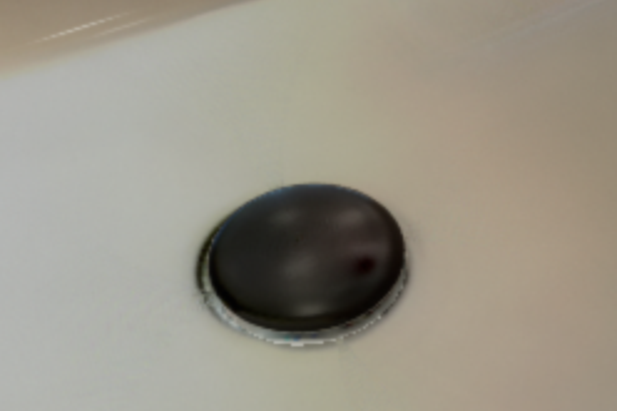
viewer distance to the dark drain plug ... 366 millimeters
the dark drain plug breadth ... 68 millimeters
